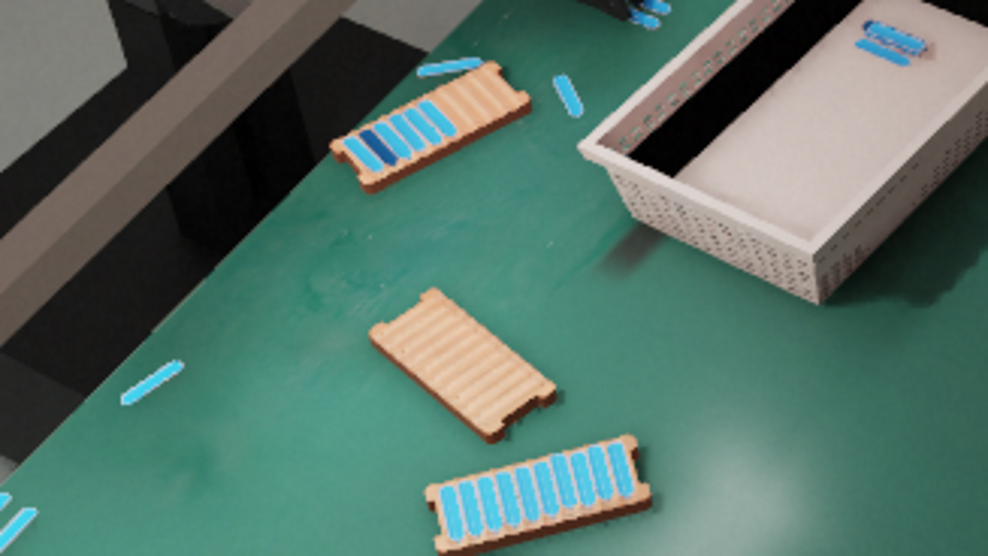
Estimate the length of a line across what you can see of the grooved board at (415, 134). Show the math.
Physical size: about 16.6 cm
Endpoints: (353, 166), (511, 87)
Apparent size = sqrt((511 - 353)^2 + (166 - 87)^2) = 177 px
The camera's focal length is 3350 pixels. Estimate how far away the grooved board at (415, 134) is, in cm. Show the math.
Distance from the camera = focal length * physical size / apparent size = 3350 * 16.6 / 177 = 314.2 cm
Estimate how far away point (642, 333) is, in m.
2.868
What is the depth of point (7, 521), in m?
2.777
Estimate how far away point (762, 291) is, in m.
2.892
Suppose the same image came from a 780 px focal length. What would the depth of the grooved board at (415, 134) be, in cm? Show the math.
Distance from the camera = focal length * physical size / apparent size = 780 * 16.6 / 177 = 73.2 cm
